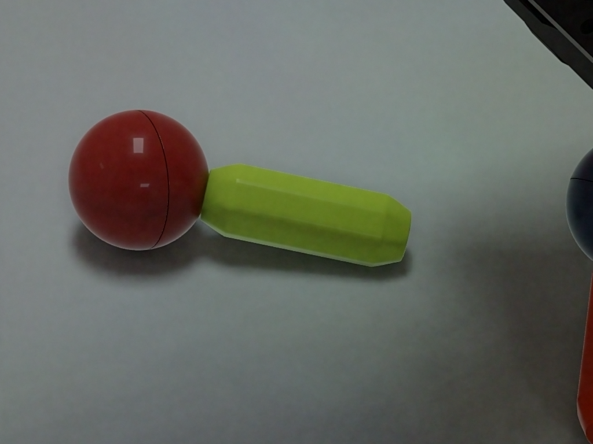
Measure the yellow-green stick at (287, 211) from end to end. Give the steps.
Physical size ≈ 5.1 cm
Opposite edges: (205, 194), (408, 236)
Apparent size = √((408 − 205)² + (236 − 194)²) = 207 px
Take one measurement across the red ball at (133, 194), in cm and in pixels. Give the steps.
Physical size ≈ 3.4 cm
Opposite edges: (122, 248), (151, 111)
Apparent size = √((151 − 122)² + (248 − 111)²) = 140 px
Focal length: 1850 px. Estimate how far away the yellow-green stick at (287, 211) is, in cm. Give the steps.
Depth = focal length × physical size / apparent size = 1850 × 5.1 / 207 = 45.6 cm
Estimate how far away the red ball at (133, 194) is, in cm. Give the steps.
Depth = focal length × physical size / apparent size = 1850 × 3.4 / 140 = 44.9 cm
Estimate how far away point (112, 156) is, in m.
0.442
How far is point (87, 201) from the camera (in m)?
0.446
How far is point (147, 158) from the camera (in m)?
0.441
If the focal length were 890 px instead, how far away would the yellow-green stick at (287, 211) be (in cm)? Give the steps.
Depth = focal length × physical size / apparent size = 890 × 5.1 / 207 = 21.9 cm
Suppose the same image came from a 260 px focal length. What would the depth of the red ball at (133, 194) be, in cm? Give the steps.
Depth = focal length × physical size / apparent size = 260 × 3.4 / 140 = 6.3 cm
